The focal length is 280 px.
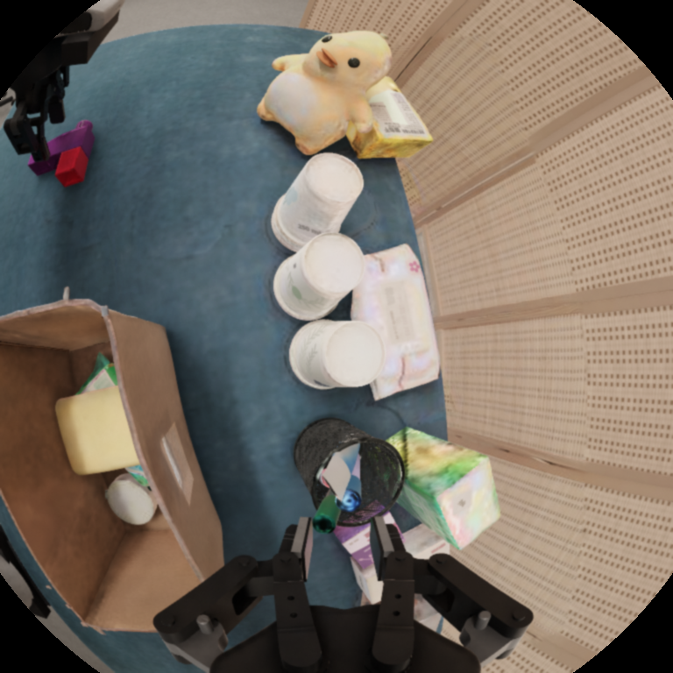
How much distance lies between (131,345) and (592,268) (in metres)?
0.93

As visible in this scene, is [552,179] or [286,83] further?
[552,179]

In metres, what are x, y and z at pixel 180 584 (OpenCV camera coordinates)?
(-0.134, 0.213, 0.150)

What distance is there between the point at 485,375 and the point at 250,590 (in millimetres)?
1061

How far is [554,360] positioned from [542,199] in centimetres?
49.7

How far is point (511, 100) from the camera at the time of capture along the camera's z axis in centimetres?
52.4

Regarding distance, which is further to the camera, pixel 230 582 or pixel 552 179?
pixel 552 179

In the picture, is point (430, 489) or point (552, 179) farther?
point (552, 179)

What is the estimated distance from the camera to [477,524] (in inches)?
8.34

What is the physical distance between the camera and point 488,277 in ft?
3.00

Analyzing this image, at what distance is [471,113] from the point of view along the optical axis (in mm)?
653

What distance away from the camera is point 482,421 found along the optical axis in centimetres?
96.8

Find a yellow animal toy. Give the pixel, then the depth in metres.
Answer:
(335, 67), 0.213 metres

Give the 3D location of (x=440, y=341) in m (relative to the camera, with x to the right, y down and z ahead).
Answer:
(0.464, 0.022, 1.208)

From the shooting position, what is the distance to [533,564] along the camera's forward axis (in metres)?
0.49

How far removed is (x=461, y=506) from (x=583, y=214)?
0.82 meters

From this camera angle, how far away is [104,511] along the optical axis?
0.19m

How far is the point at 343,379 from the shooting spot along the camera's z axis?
224 millimetres

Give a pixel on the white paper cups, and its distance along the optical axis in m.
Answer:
(330, 186), 0.218 m

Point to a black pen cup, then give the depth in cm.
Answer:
(330, 436), 24.2 cm
